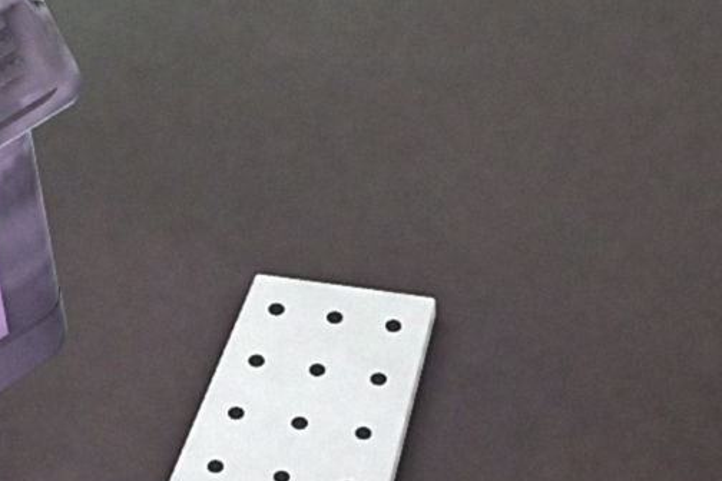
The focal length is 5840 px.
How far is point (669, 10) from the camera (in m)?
5.012
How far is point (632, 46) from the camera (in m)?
4.986
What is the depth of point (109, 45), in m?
5.027
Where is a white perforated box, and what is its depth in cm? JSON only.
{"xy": [285, 390], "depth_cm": 472.0}
